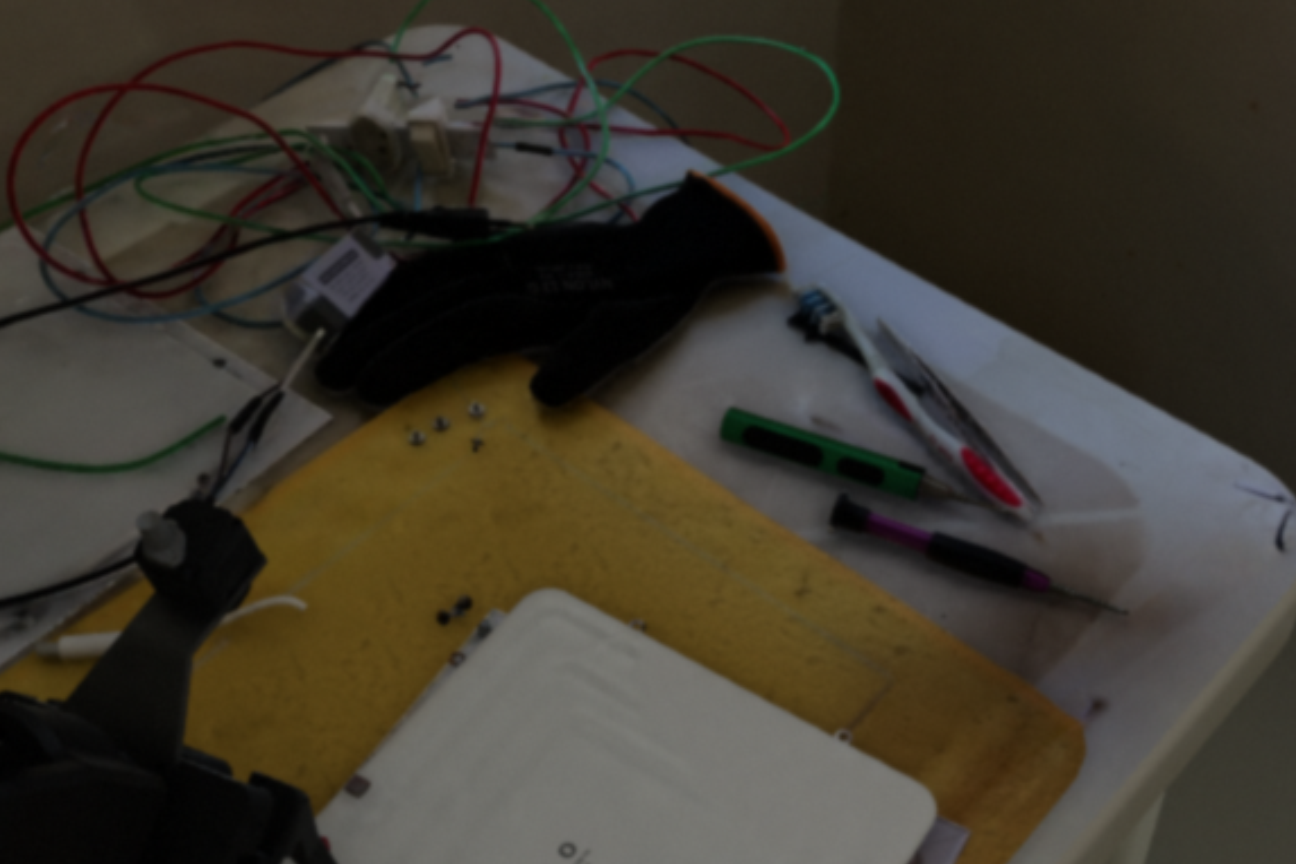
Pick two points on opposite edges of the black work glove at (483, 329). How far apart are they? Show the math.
True size ≈ 23.0 cm
Edges: (319, 379), (779, 241)
Size in the image = √((779 − 319)² + (379 − 241)²) = 480 px
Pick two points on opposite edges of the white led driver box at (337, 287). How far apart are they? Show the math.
True size ≈ 6.1 cm
Edges: (293, 332), (379, 245)
Size in the image = √((379 − 293)² + (332 − 245)²) = 122 px
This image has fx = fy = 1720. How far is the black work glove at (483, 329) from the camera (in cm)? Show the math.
Distance = focal length × true size / size in the image = 1720 × 23.0 / 480 = 82.4 cm
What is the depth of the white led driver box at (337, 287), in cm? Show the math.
Distance = focal length × true size / size in the image = 1720 × 6.1 / 122 = 86.0 cm
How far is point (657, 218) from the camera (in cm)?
86.6
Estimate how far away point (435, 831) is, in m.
0.633
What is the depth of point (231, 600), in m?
0.535
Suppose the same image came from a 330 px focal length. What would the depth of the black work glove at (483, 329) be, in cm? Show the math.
Distance = focal length × true size / size in the image = 330 × 23.0 / 480 = 15.8 cm
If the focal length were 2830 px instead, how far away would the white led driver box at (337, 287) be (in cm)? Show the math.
Distance = focal length × true size / size in the image = 2830 × 6.1 / 122 = 141.5 cm
